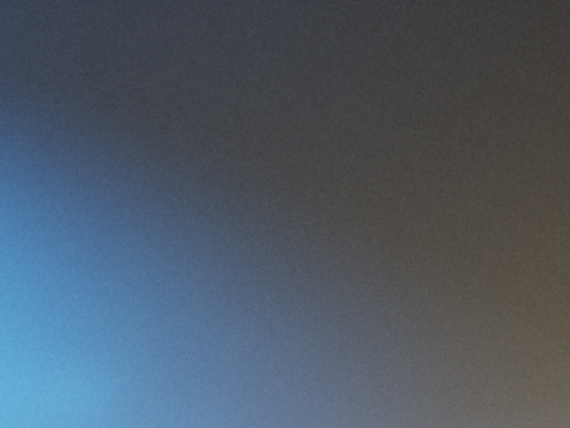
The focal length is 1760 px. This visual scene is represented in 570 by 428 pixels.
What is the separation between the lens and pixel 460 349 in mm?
2173

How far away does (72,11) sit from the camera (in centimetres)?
151.8

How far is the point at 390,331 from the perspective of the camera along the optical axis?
6.845ft

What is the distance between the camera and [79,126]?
5.357ft

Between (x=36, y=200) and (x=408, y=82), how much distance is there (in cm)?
38.3

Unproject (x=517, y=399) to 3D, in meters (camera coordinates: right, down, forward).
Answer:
(0.306, 0.243, 2.320)

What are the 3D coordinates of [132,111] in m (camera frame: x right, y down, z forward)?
(-0.142, -0.095, 1.641)

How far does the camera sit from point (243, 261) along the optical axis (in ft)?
6.169

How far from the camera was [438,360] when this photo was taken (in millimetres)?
2176

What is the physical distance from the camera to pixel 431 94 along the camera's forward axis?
177.0cm

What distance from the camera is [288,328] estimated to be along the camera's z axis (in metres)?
2.009

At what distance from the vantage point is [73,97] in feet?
5.251

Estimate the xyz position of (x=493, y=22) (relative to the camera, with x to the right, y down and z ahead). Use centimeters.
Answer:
(20.1, -18.5, 171.7)

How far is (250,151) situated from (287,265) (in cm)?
20.9

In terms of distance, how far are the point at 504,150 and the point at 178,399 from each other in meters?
0.484
